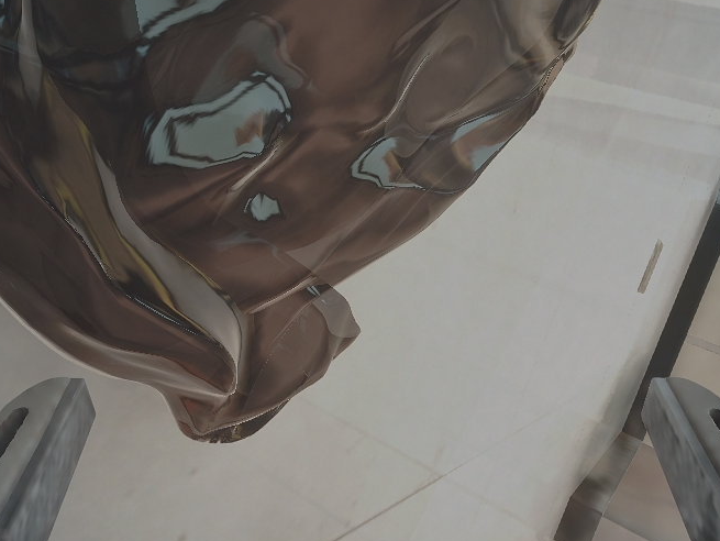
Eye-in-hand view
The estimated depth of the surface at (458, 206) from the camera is 42.1 centimetres.
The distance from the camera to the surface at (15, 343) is 18.5 centimetres.
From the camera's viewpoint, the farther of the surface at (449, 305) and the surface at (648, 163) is the surface at (648, 163).
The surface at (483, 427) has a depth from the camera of 69.1 centimetres.
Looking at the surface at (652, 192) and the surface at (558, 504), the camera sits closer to the surface at (652, 192).
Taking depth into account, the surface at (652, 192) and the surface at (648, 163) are 16.7 centimetres apart.
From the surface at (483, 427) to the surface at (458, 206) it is 33.9 centimetres.
